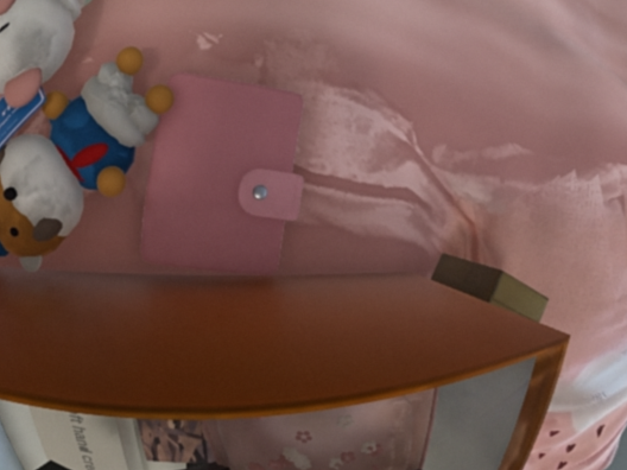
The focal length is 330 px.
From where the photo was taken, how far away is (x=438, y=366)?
0.248ft

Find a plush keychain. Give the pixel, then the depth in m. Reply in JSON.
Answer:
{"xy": [80, 152], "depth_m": 0.118}

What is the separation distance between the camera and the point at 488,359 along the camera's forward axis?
7.7 centimetres

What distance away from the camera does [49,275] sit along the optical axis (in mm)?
131

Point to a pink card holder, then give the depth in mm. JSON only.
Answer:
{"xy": [253, 132], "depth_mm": 148}

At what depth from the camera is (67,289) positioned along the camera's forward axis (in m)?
0.12

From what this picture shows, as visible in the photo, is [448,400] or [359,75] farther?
[359,75]

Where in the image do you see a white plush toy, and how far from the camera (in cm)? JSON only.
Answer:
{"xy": [38, 33], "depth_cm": 9.0}

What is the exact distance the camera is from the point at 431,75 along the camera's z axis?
7.33 inches

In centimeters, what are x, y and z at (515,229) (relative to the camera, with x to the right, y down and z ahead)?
(15.5, -0.4, 22.2)

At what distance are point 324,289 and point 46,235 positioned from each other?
0.13 metres

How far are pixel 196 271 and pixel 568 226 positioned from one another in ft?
0.90

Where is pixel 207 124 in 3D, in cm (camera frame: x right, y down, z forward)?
(-4.9, -5.0, 14.2)

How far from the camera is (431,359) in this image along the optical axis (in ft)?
0.26

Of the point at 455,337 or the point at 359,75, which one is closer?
the point at 455,337

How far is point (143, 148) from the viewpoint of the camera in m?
0.15

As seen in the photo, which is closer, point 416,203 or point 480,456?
point 480,456

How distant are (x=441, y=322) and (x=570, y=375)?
0.22m

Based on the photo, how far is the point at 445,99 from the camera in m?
0.19

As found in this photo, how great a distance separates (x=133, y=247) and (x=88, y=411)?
11.9cm
